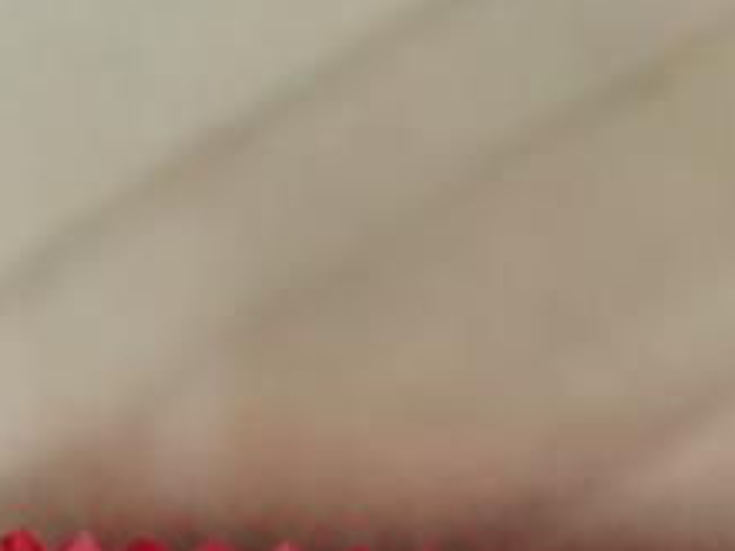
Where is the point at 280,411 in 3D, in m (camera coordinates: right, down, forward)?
(-0.004, 0.007, 0.081)

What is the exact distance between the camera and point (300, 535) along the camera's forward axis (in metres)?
0.081

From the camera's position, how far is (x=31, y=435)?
81 millimetres

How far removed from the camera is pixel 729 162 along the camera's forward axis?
7.9 cm

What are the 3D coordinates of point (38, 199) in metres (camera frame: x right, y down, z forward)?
(-0.016, -0.004, 0.081)

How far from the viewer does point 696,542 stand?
3.16 inches

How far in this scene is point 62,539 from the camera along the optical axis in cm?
8.2

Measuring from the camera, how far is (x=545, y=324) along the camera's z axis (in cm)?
8.0

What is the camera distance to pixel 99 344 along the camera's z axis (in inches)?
3.19

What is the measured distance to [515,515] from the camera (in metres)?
0.081

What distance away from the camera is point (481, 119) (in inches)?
3.13
